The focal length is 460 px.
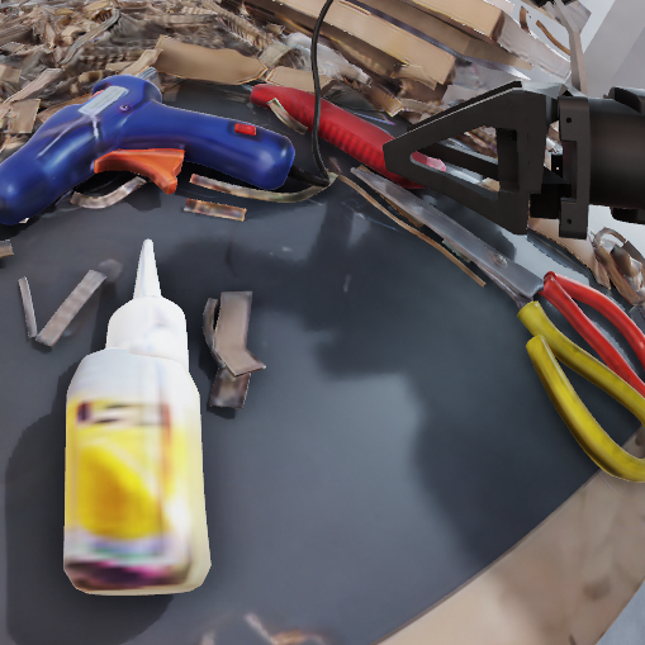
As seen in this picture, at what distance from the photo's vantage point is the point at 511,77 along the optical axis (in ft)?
1.04

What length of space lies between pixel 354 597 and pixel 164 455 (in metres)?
0.07

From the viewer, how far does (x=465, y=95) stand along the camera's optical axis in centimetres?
32.2

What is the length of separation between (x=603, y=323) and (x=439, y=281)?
5.20 inches

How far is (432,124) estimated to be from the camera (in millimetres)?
201

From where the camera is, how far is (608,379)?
0.653 ft

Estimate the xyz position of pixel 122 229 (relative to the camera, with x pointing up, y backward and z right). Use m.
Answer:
(0.037, -0.162, -0.076)

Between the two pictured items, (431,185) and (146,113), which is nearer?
(146,113)

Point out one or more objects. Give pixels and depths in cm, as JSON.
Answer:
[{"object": "short offcut", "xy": [67, 312], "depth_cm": 12.9}, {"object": "blue hot glue gun", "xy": [137, 132], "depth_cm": 17.0}]

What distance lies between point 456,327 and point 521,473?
0.07m

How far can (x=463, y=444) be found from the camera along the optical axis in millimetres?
154

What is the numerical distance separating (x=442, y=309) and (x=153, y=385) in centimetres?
13.4

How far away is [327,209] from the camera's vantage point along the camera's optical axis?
0.698ft

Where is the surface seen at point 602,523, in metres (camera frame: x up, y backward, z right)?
(-0.080, -0.154, 0.121)

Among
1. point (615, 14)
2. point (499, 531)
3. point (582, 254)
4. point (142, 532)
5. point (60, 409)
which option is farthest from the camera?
point (615, 14)

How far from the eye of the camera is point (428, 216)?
8.99 inches

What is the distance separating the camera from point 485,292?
217mm

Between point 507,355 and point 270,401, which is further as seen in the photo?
point 507,355
